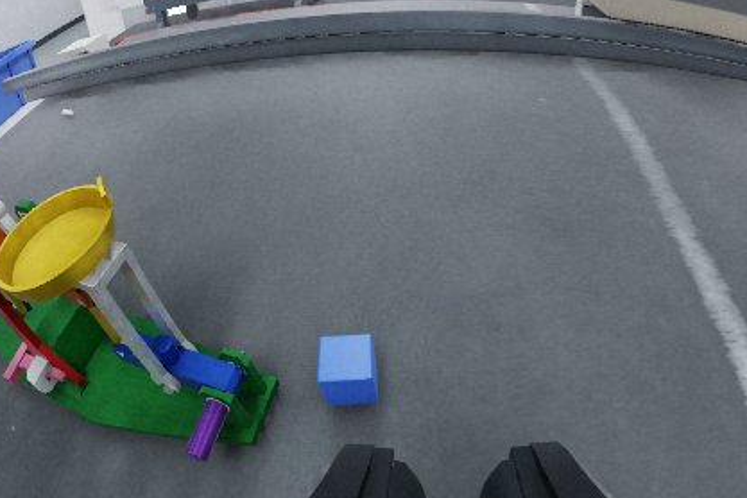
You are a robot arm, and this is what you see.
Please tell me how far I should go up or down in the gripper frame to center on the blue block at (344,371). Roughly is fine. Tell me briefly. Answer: It's 2 inches down in the gripper's frame.
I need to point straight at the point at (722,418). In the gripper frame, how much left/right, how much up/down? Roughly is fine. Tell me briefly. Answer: It's 9 inches to the right and 4 inches down.
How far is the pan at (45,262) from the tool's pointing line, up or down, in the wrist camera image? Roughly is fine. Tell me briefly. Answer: Nudge it 1 inch up.
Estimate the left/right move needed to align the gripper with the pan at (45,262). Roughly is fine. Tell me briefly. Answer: Looks like 9 inches to the left.
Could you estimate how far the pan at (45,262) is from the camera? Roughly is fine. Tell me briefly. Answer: Estimated at 7 inches.
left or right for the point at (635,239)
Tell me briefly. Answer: right
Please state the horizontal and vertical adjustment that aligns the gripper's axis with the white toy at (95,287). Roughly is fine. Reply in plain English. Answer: Needs 7 inches to the left and 1 inch up to point at the white toy at (95,287).
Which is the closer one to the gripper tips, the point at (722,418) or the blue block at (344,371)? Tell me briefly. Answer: Closer one's the blue block at (344,371).
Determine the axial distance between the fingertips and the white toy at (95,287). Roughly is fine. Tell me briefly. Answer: 4 inches forward.
